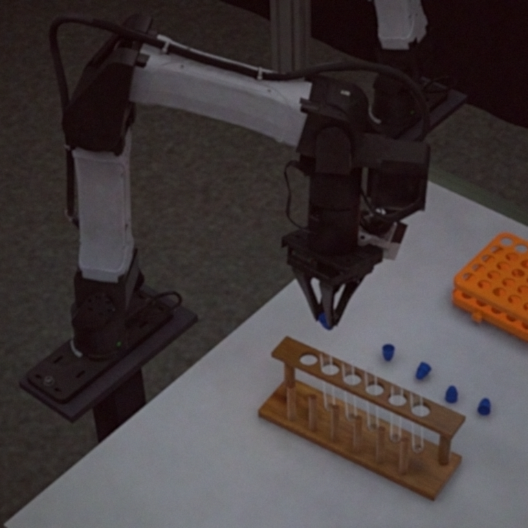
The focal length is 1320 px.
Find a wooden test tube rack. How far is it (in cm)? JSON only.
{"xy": [389, 462], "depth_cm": 151.3}
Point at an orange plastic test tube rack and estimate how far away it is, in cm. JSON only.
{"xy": [505, 277], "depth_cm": 169.1}
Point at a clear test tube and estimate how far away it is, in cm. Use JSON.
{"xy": [370, 383], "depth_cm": 149.3}
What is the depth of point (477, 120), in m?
3.010
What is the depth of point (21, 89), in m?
3.158
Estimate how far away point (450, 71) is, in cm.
303.2
